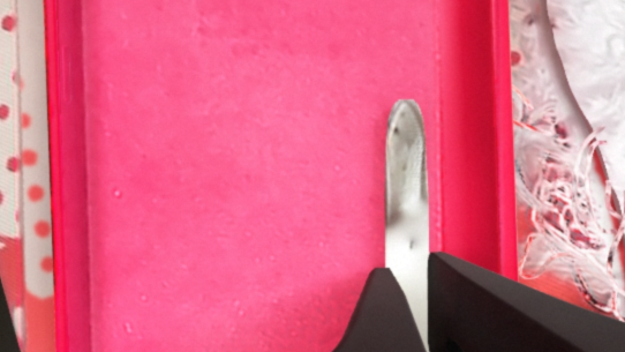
the spot at pixel (x=49, y=277) camera distance (metres) = 0.086
estimated depth of the spot at pixel (x=97, y=192) (metres) = 0.081
depth of the spot at pixel (x=533, y=64) (metres) = 0.077
the spot at pixel (x=276, y=232) depth estimate (metres) = 0.079
